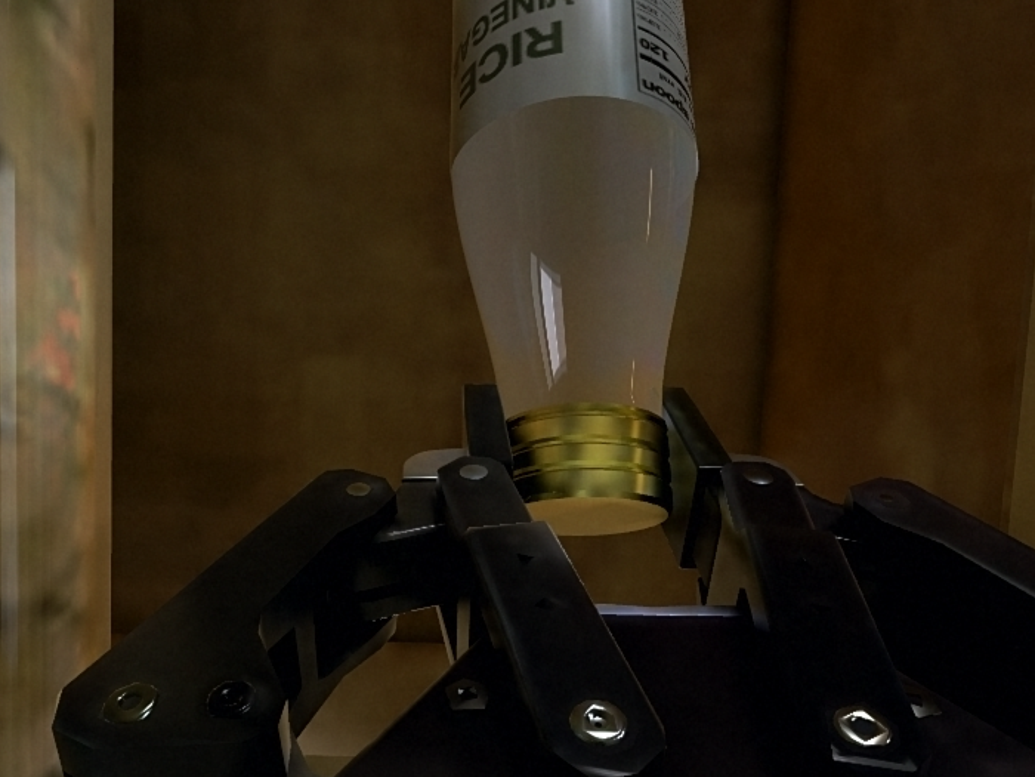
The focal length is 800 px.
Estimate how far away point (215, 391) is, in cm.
26.5
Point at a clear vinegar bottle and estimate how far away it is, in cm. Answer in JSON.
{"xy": [602, 224], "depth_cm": 15.1}
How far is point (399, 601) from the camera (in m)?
0.13
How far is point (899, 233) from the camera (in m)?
0.19
